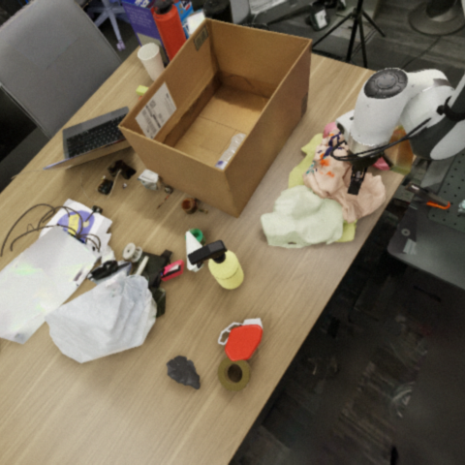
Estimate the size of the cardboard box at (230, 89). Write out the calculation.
Actual span ≈ 53.8 cm
Edges: (169, 185), (268, 31)
Span in pixels = √((268 − 169)² + (185 − 31)²) = 183 px
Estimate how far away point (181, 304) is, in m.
0.92
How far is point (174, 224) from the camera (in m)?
1.02
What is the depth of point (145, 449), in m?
0.79
